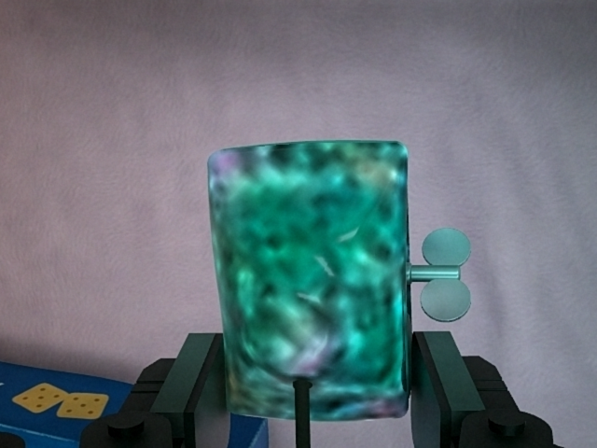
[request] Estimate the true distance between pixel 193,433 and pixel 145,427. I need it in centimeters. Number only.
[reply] 1.0
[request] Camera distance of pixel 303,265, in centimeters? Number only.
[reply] 13.2
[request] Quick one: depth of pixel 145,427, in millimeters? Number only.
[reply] 111
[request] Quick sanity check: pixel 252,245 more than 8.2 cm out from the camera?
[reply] Yes
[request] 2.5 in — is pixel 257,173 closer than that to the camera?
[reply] No
